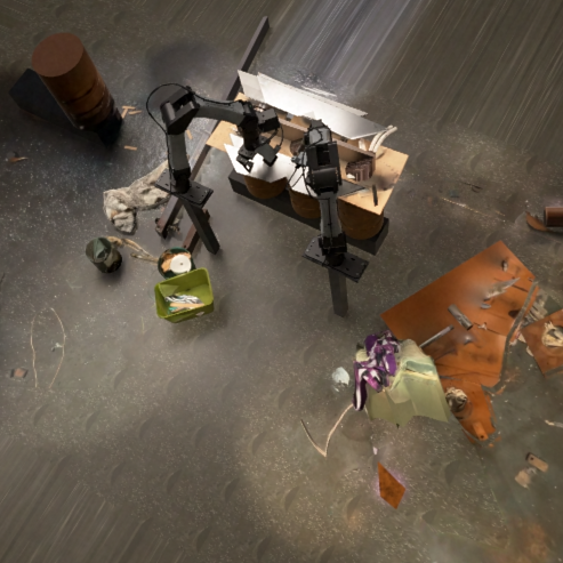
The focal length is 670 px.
1. How far are the grey-green cylindrical container located at <113, 259> and the lime green tub located at <171, 288> from each other, in metres?
Approximately 0.3 metres
2. In this photo, does the grey metal sheet located at <273, 89> lie less than 4.6 metres from the point the shot was taken from?
Yep
3. For this image, is the grey-green cylindrical container located at <113, 259> less than 5.8 metres away from the camera?
Yep
4. For this image, determine the depth of the pale green container located at <410, 396>. Answer in metres.
Approximately 2.2 metres
